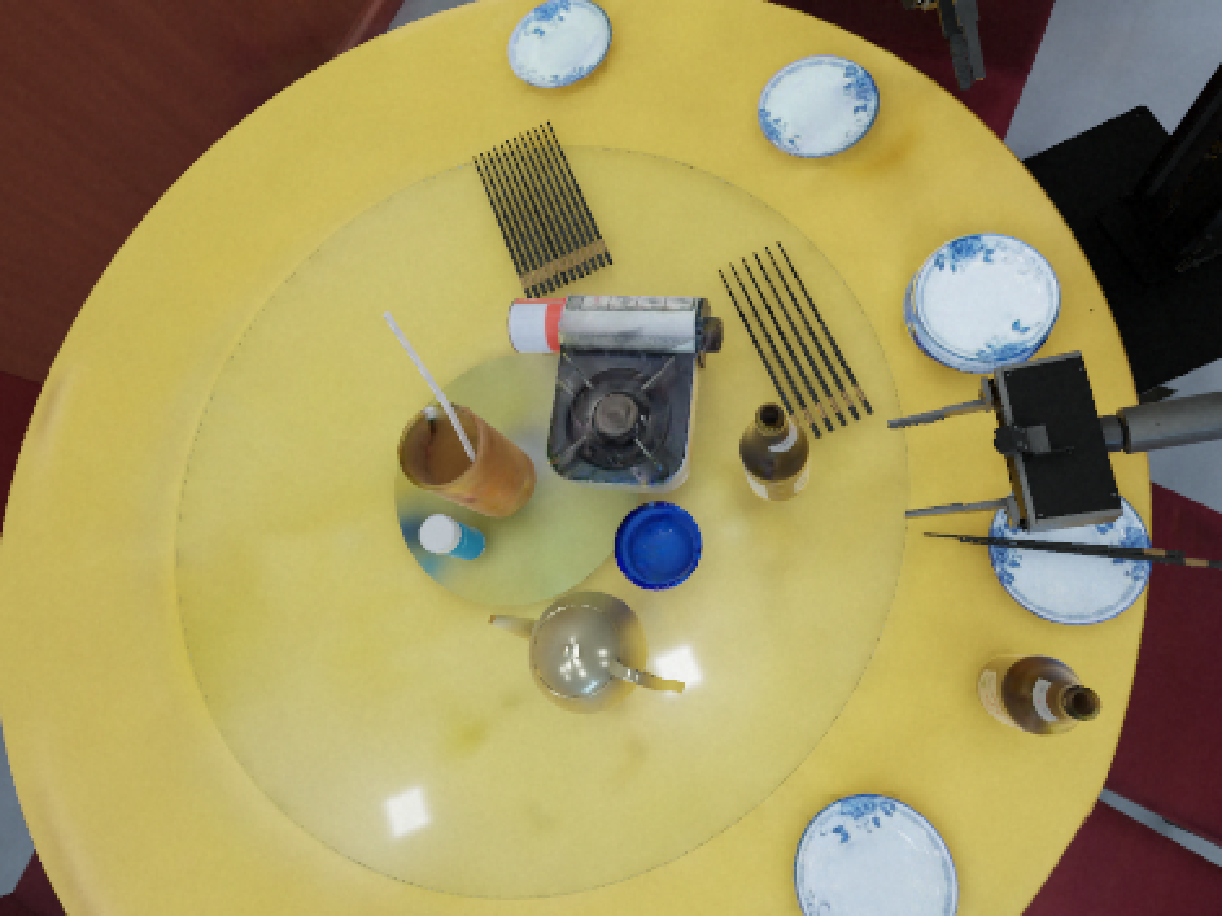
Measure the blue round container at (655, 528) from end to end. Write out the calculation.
Physical size ≈ 10.2 cm
Endpoints: (658, 501), (658, 590)
Apparent size = 590 - 501 = 89 px
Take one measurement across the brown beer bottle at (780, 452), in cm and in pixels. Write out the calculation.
Physical size ≈ 7.1 cm
Endpoints: (739, 452), (809, 452)
Apparent size = 809 - 739 = 70 px
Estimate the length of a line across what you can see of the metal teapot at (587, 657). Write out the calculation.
Physical size ≈ 12.7 cm
Endpoints: (569, 594), (602, 710)
Apparent size = √((602 - 569)² + (710 - 594)²) = 121 px
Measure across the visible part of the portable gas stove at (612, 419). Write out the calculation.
Physical size ≈ 23.6 cm
Endpoints: (611, 490), (615, 296)
Apparent size = √((615 - 611)² + (490 - 296)²) = 194 px
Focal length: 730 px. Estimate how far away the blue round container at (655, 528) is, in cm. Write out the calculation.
Depth = focal length × physical size / apparent size = 730 × 10.2 / 89 = 83.7 cm
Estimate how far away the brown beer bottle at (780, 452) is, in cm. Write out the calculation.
Depth = focal length × physical size / apparent size = 730 × 7.1 / 70 = 74.0 cm
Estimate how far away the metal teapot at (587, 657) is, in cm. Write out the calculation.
Depth = focal length × physical size / apparent size = 730 × 12.7 / 121 = 76.6 cm
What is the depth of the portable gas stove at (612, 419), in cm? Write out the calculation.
Depth = focal length × physical size / apparent size = 730 × 23.6 / 194 = 88.8 cm
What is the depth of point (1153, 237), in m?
1.261
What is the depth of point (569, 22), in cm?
113.6
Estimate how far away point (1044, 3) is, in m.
1.192
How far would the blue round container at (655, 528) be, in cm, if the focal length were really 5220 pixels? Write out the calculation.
Depth = focal length × physical size / apparent size = 5220 × 10.2 / 89 = 598.2 cm
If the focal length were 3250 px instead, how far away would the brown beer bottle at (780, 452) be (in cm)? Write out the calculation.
Depth = focal length × physical size / apparent size = 3250 × 7.1 / 70 = 329.6 cm
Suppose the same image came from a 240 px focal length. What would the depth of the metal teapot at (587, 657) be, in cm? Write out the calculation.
Depth = focal length × physical size / apparent size = 240 × 12.7 / 121 = 25.2 cm
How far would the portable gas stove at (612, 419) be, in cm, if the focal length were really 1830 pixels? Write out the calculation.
Depth = focal length × physical size / apparent size = 1830 × 23.6 / 194 = 222.6 cm
